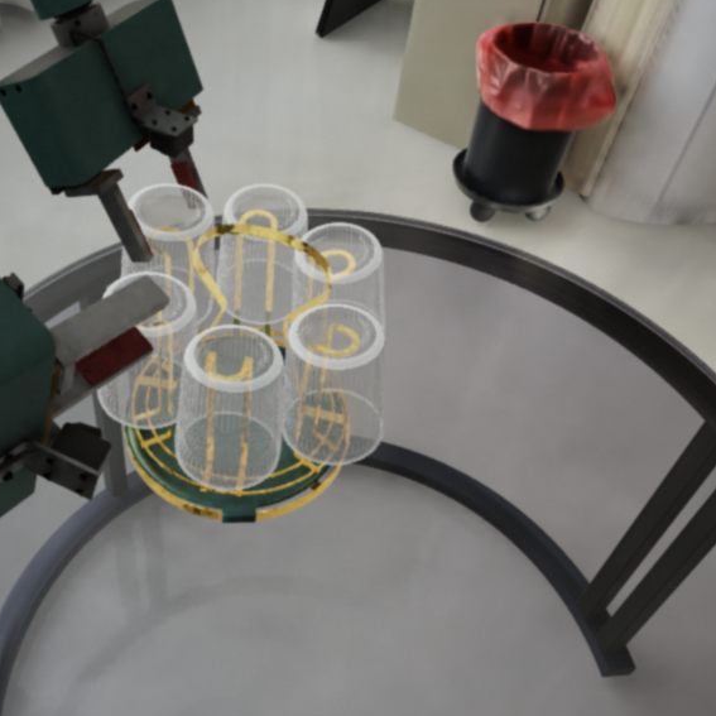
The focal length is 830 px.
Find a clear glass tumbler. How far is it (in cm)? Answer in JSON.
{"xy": [239, 384], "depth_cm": 53.9}
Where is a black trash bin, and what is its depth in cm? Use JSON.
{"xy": [529, 63], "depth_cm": 159.0}
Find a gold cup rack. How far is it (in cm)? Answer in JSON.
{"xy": [216, 230], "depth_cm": 57.9}
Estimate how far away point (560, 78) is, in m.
1.407
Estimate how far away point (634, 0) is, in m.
1.445
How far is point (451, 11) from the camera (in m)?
1.683
